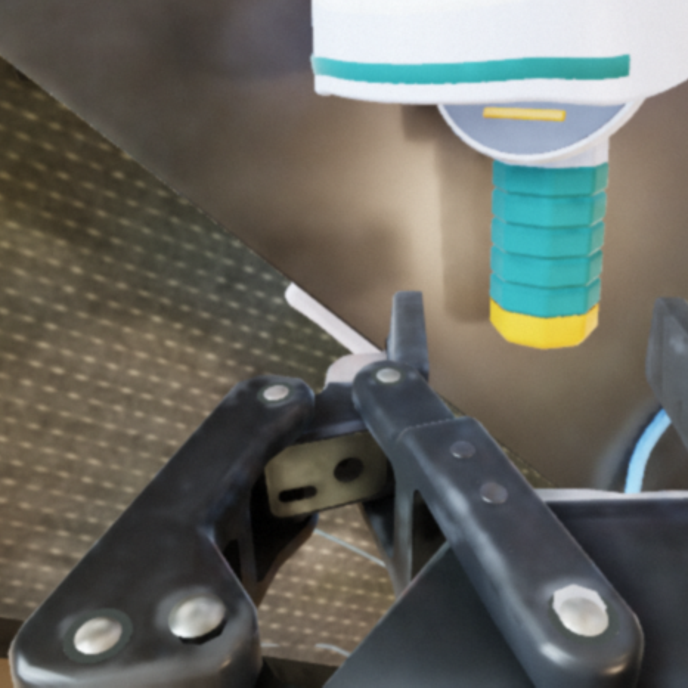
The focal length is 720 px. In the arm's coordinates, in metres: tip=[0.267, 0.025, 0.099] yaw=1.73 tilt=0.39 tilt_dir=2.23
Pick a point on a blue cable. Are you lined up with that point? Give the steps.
Blue cable: pixel (635, 474)
Going straight down, the gripper lands at: (436, 273)
Offset right in the image: about 0.079 m
Offset up in the image: about -0.080 m
Image right, in the arm's axes = (cos(yaw), sin(yaw)) = (cos(1.73), sin(1.73)) = (-0.159, 0.987)
Image up, in the arm's axes = (-sin(yaw), cos(yaw)) = (-0.987, -0.159)
Move = offset right * image right + offset up * image up = 0.079 * (-0.159, 0.987) + (-0.080) * (-0.987, -0.159) = (0.066, 0.091) m
Target = tip + move = (0.267, 0.025) + (0.066, 0.091) = (0.333, 0.116) m
Distance to move = sqrt(0.066^2 + 0.091^2) = 0.112 m
Lined up (within 0.02 m)? 0.112 >= 0.02, so no
